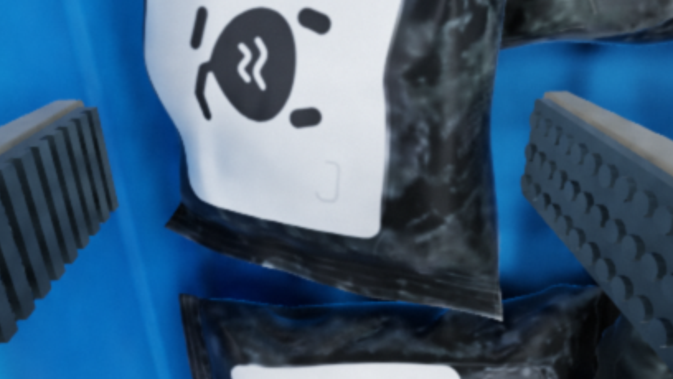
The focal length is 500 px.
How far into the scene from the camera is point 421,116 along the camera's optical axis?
0.090 meters

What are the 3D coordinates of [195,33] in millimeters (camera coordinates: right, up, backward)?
(-28, 32, -102)

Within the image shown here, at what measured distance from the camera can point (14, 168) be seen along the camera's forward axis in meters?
0.063

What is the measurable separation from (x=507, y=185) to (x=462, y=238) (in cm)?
5.2

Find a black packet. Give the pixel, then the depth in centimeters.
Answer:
[380, 60], 9.1 centimeters

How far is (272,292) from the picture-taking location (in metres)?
0.164

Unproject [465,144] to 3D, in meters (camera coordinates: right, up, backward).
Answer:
(0.024, 0.008, -0.091)

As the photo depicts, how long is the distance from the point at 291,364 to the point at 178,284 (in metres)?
0.042

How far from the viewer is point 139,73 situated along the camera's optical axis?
0.409ft

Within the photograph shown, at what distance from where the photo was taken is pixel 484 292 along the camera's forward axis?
0.102 metres

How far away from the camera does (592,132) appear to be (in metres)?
0.069

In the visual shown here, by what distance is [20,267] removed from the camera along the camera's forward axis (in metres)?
0.064

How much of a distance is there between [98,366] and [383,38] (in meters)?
0.102

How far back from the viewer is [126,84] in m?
0.121

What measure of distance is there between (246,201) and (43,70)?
0.048 metres
